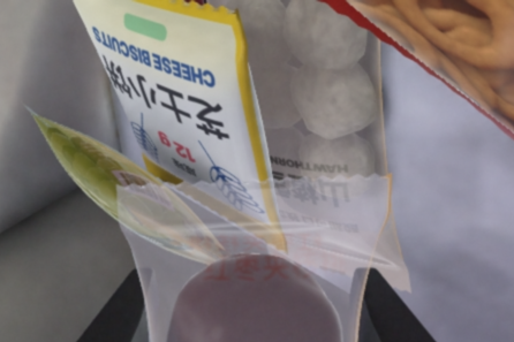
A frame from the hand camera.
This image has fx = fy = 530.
Query: Horizontally speaking, is the green raisin pack at (101, 176) right of the tool tip? Answer yes or no.
Result: No.
Query: Please estimate how far the green raisin pack at (101, 176) lies ahead of the gripper tips along its pointing axis.
Result: 1.1 inches.
